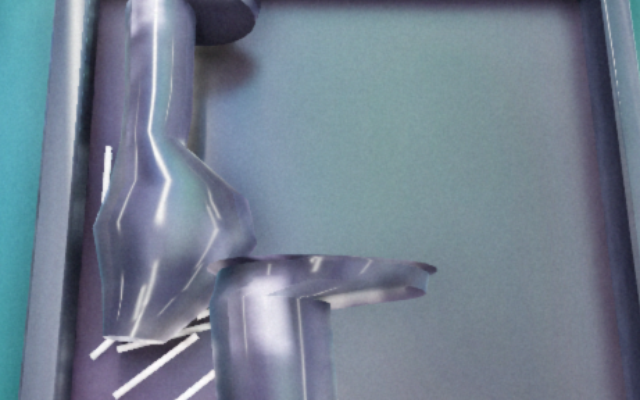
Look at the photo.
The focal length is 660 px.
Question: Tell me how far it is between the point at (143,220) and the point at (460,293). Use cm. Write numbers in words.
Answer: Eight centimetres.

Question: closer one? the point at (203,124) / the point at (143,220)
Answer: The point at (143,220).

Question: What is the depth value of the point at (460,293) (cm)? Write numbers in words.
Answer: Seventeen centimetres.

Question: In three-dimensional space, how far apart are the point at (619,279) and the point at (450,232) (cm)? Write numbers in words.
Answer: Four centimetres.

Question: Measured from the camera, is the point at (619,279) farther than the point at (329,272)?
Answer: Yes.

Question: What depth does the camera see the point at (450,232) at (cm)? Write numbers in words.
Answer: Eighteen centimetres.

